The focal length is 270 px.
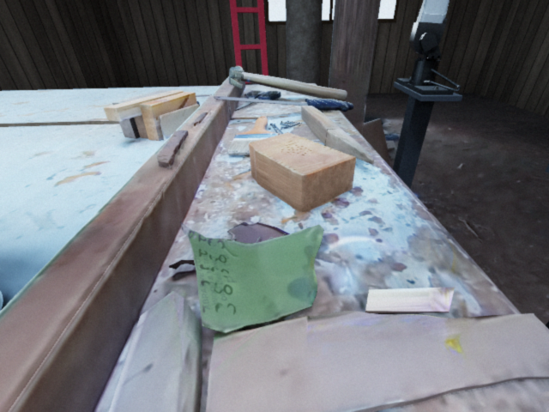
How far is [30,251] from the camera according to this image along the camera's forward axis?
0.222 m

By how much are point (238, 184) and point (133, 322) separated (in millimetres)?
180

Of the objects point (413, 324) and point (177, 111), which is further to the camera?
point (177, 111)

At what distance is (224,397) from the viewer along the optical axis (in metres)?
0.120

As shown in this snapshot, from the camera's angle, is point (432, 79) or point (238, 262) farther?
point (432, 79)

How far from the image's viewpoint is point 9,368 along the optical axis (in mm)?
98

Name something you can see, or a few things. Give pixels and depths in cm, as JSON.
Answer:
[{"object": "orange wood block", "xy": [324, 173], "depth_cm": 24.7}, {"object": "green sheet", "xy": [284, 273], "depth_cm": 18.6}]

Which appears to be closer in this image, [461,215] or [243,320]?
[243,320]

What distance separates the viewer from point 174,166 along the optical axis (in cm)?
24.3

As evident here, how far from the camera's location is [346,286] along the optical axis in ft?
0.583

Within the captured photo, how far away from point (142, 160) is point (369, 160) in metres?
0.302

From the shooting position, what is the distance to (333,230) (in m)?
0.229

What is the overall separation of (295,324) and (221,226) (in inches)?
4.75

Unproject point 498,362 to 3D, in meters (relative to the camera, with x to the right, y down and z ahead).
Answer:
(0.111, 0.078, 0.127)

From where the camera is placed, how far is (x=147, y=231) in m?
0.182

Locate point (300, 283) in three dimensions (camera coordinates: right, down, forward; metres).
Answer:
(0.018, 0.053, 0.179)

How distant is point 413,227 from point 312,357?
15.2 centimetres

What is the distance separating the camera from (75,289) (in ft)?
0.417
